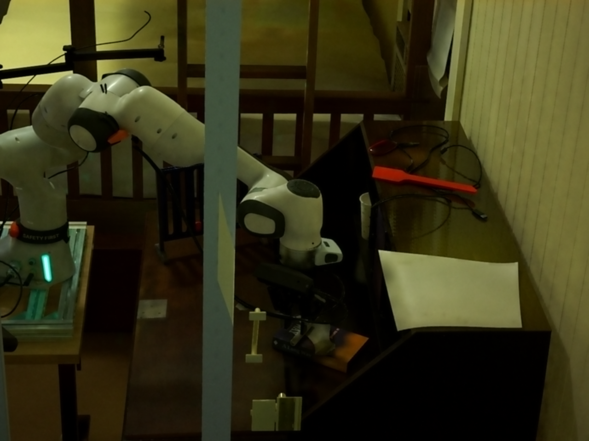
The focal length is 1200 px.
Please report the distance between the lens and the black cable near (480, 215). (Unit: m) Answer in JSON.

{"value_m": 2.72}

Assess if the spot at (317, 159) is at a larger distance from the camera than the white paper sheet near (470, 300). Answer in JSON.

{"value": true}

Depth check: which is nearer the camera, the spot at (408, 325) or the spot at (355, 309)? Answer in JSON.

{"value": "spot at (408, 325)"}

